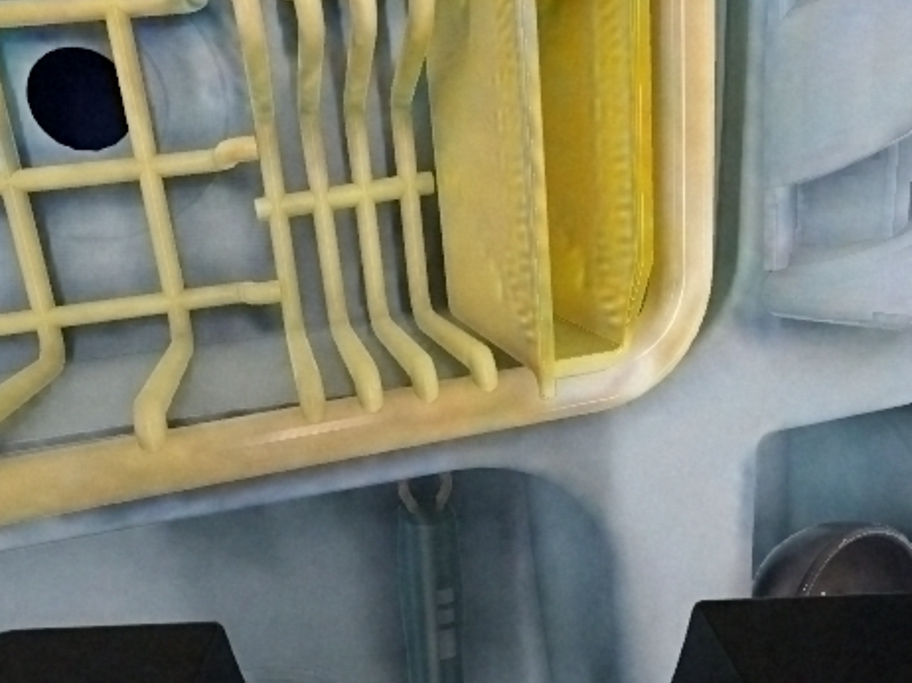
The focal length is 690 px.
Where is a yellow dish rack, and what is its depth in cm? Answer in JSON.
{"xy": [585, 2], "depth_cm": 9.9}
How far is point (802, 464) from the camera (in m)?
0.157
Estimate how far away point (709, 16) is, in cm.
9.3
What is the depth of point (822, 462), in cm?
15.1
